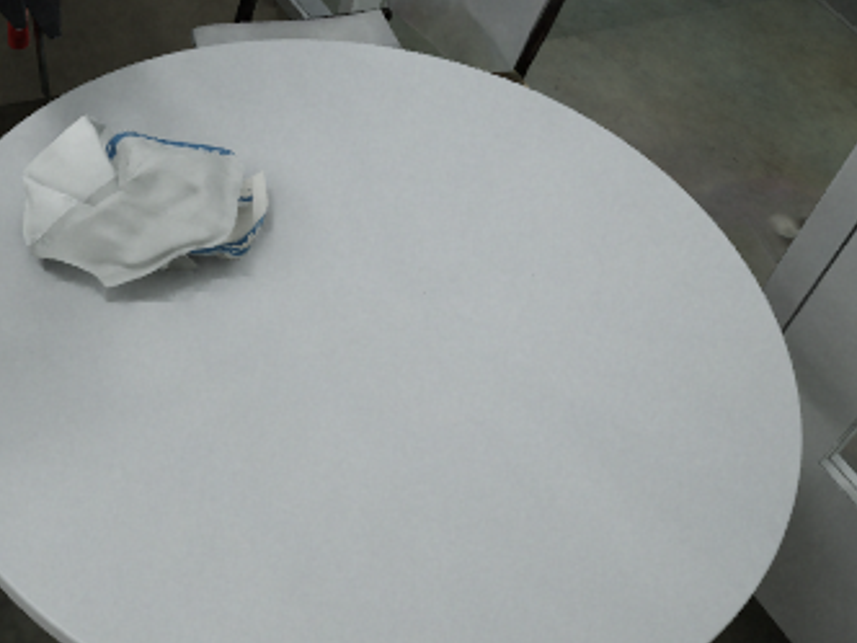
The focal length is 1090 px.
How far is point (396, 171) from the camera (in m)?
1.260
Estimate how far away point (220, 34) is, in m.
1.807
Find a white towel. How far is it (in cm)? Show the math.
Location: (132, 197)
Edge pixels: (26, 186), (257, 234)
Apparent size = √((257 − 26)² + (234 − 186)²) = 236 px
Physical size ≈ 22.3 cm
Distance = focal length × physical size / apparent size = 1090 × 22.3 / 236 = 103.0 cm
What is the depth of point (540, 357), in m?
1.125
